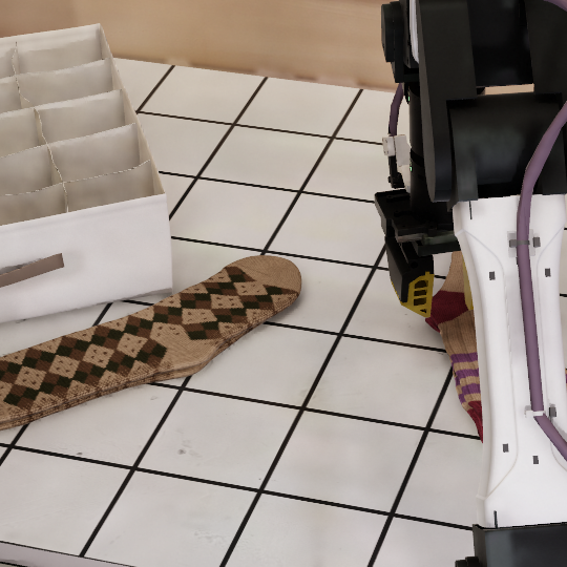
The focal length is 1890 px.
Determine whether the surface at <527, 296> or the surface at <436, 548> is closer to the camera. the surface at <527, 296>
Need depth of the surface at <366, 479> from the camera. approximately 1.39 m
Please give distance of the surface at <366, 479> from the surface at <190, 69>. approximately 0.66 m
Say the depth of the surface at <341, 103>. approximately 1.85 m
